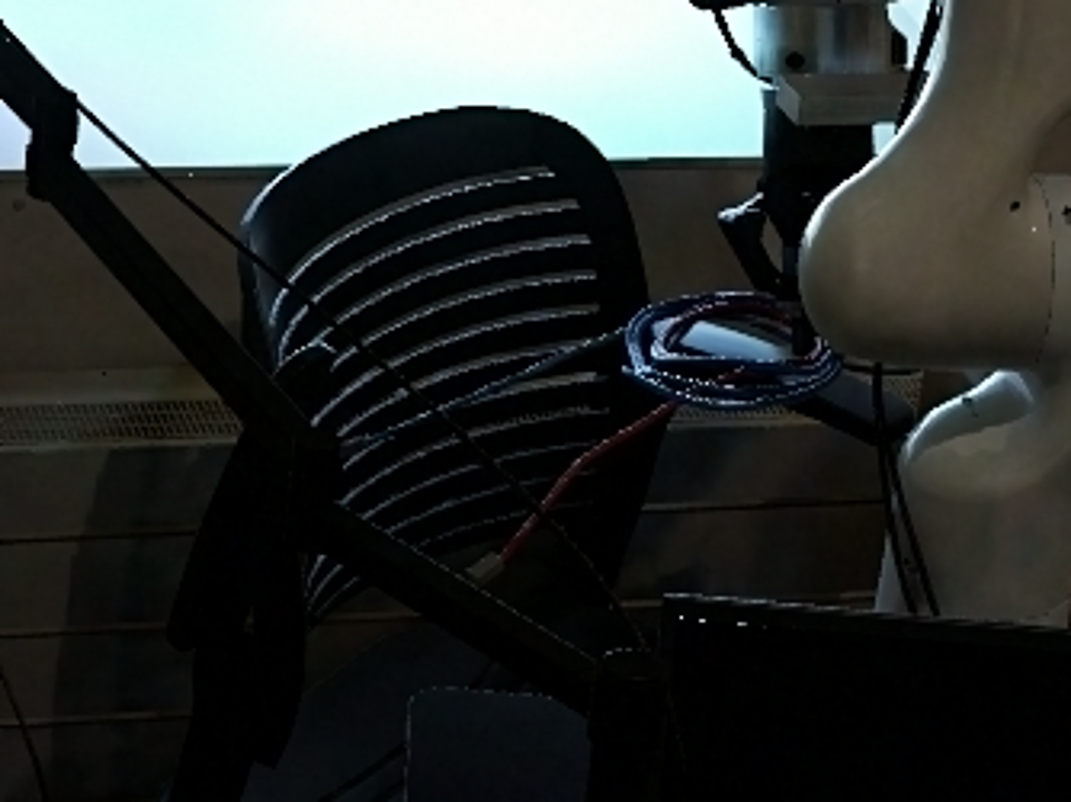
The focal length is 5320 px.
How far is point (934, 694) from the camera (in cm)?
265.4
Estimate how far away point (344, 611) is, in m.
3.881
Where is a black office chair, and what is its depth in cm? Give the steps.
Pixel: (485, 145)
Edges: (409, 116), (467, 361)
Apparent size = √((467 - 409)² + (361 - 116)²) = 252 px
Real size ≈ 18.0 cm
Distance = focal length · real size / apparent size = 5320 · 18.0 / 252 = 380.0 cm
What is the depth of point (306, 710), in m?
3.780
